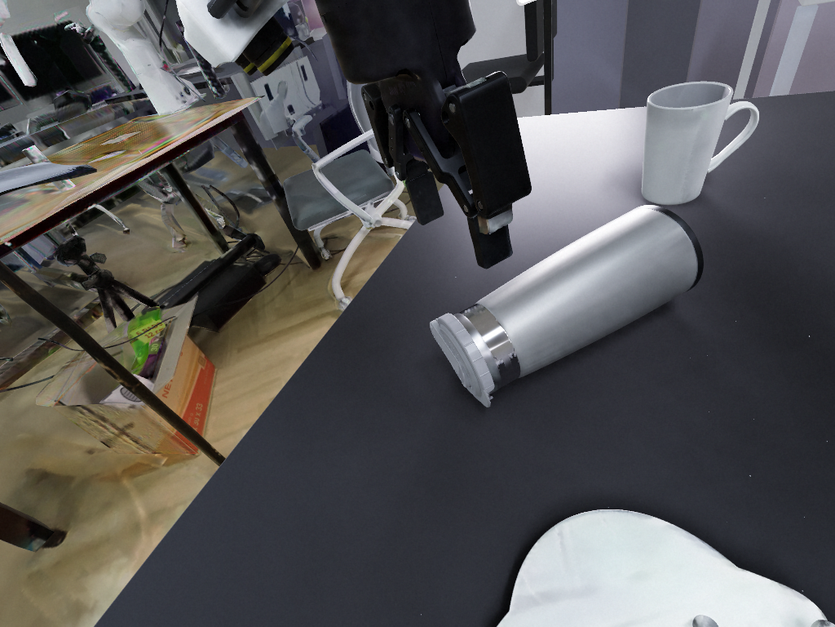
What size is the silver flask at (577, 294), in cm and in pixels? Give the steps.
Actual span: about 22.1 cm
Opposite edges: (478, 349), (693, 232)
Span in pixels = sqrt((693 - 478)^2 + (349 - 232)^2) = 245 px
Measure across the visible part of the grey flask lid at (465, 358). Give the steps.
Actual span: about 8.9 cm
Opposite edges: (440, 316), (490, 399)
Span in pixels = sqrt((490 - 440)^2 + (399 - 316)^2) = 97 px
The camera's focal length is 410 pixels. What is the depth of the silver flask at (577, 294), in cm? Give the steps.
Distance from the camera = focal length * actual span / span in pixels = 410 * 22.1 / 245 = 37.0 cm
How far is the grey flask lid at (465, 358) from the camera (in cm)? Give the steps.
Distance from the camera = focal length * actual span / span in pixels = 410 * 8.9 / 97 = 37.6 cm
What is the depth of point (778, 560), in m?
0.251
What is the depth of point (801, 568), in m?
0.246
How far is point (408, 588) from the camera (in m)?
0.288
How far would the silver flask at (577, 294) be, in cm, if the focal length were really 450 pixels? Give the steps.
Distance from the camera = focal length * actual span / span in pixels = 450 * 22.1 / 245 = 40.6 cm
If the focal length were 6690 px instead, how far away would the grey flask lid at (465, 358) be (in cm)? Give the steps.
Distance from the camera = focal length * actual span / span in pixels = 6690 * 8.9 / 97 = 613.8 cm
